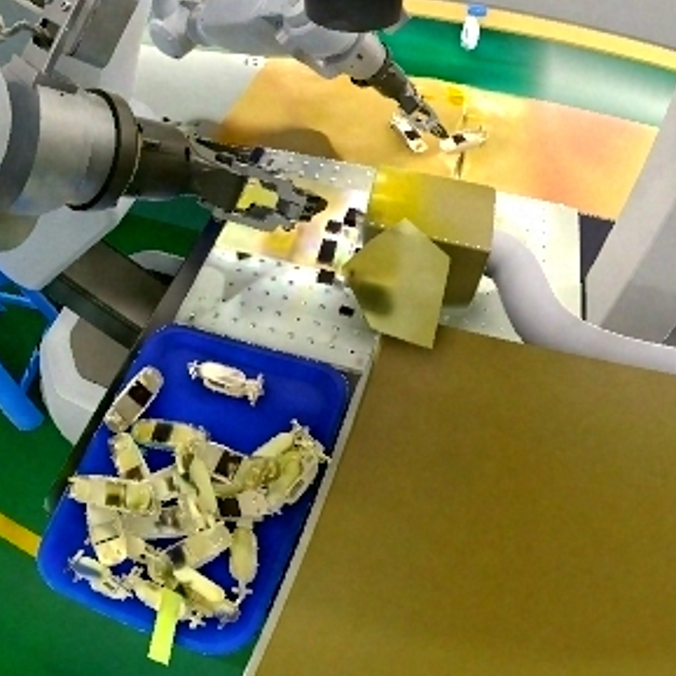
Tell me which of the spot at pixel 298,197 and the spot at pixel 450,171 is more distant from the lens.
A: the spot at pixel 298,197 B: the spot at pixel 450,171
B
How far off is the brown rectangular slab at 644,546 from whoever took this picture?
A: 8 inches B: 15 inches
B
I'm trying to figure out if the spot at pixel 571,90 or the spot at pixel 15,64 is closer to the camera. Which?
A: the spot at pixel 15,64 B: the spot at pixel 571,90
A
Estimate how far from the lens the spot at pixel 230,345 is.
A: 25 inches B: 17 inches
A
What is the depth value of the spot at pixel 115,291?
A: 25 inches B: 39 inches
B
At what distance from the camera does the spot at pixel 387,340 appear?
A: 18 inches B: 10 inches
A
Could you work out the distance between the brown rectangular slab at 644,546 and the spot at pixel 298,197?
A: 15 inches B: 10 inches C: 30 inches D: 21 inches
A
Estimate the distance that separates the spot at pixel 387,340 and the spot at pixel 571,90.
A: 34 inches B: 59 inches
A
